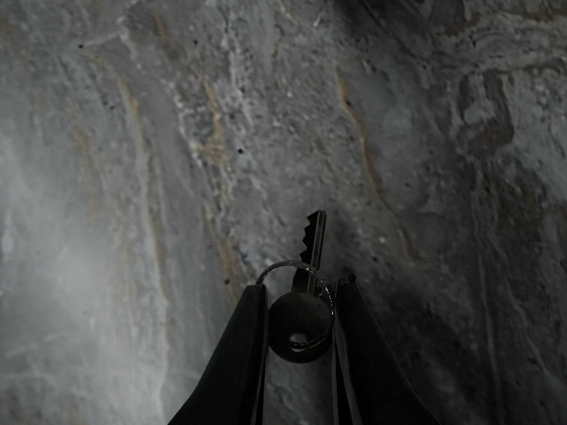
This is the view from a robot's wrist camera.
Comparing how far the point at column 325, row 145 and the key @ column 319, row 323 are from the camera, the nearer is the key @ column 319, row 323.
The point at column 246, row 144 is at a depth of 145mm.
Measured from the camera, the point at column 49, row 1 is 145mm away.
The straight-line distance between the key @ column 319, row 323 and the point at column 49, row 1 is 131mm.
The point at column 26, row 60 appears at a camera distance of 143mm.
